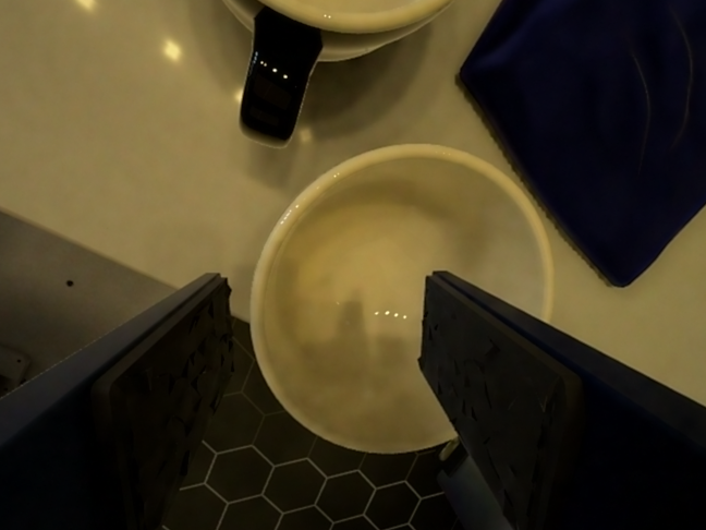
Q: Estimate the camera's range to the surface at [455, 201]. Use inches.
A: 5.5 in
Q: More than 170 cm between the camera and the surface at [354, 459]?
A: No
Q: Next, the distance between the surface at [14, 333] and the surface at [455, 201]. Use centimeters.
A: 78.8 cm
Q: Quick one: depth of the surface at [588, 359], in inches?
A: 1.7 in
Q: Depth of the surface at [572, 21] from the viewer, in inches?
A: 6.8 in
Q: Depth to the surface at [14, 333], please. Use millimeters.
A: 567 mm
